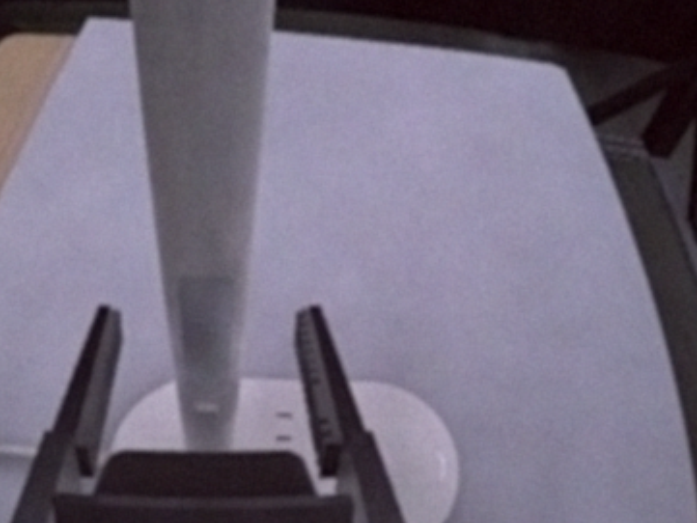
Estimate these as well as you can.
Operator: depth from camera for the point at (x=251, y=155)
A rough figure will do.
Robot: 10 centimeters
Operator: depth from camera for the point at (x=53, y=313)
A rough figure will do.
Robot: 33 centimeters
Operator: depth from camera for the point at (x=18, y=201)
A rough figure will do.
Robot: 37 centimeters
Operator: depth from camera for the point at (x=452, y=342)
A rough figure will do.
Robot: 38 centimeters
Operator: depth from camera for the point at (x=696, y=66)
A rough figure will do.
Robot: 132 centimeters
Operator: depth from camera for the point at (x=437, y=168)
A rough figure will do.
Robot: 46 centimeters
